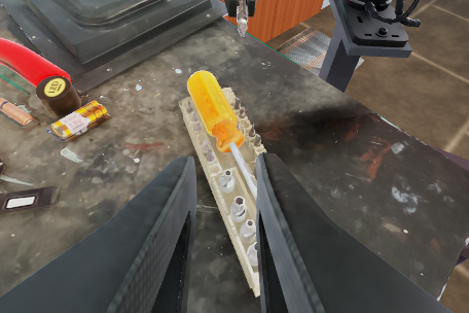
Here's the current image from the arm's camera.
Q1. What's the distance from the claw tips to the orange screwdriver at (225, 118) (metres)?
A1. About 0.182 m.

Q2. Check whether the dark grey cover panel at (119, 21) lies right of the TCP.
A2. no

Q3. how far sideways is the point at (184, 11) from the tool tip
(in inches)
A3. 2.5 in left, approximately.

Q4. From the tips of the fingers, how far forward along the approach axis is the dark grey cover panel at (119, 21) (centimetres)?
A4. Something like 33.7 cm.

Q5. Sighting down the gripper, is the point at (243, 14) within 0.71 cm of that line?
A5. no

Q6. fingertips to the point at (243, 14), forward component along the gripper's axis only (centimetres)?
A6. Looks like 10.0 cm.

